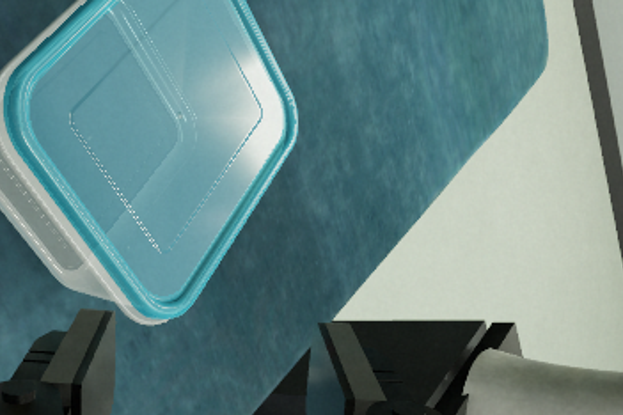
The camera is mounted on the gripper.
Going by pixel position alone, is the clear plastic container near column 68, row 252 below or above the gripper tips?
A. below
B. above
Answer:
B
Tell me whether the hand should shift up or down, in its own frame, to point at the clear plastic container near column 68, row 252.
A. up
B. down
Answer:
B
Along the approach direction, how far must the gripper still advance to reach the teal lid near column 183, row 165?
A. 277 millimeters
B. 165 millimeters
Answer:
B
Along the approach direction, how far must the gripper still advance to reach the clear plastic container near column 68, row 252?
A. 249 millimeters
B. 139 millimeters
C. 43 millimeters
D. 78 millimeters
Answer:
B
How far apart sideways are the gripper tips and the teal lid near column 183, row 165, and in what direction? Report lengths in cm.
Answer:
1.3 centimeters left.
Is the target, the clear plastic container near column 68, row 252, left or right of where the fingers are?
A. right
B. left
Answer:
B
